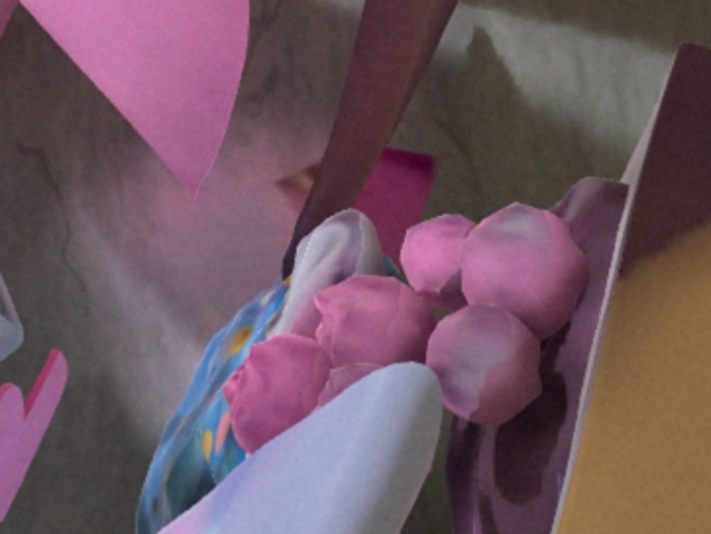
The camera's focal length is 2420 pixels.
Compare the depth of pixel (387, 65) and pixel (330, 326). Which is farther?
Pixel (387, 65).
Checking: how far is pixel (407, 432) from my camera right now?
~16.5 in.
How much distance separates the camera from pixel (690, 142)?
~18.5 in.
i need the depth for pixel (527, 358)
~18.4 in.
